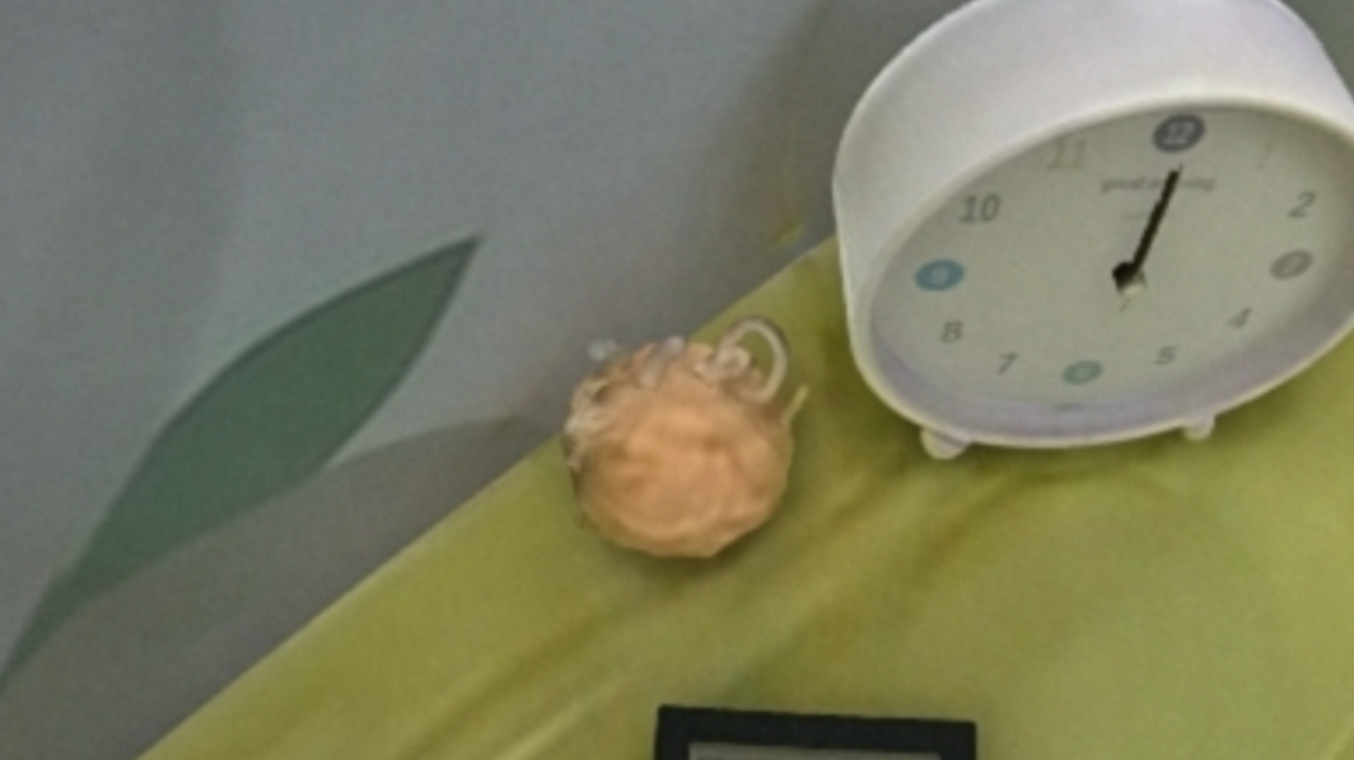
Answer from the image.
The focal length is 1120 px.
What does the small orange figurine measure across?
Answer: The span of the small orange figurine from edge to edge is 5.1 centimeters.
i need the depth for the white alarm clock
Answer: The white alarm clock lies at roughly 18.3 centimeters from the camera.
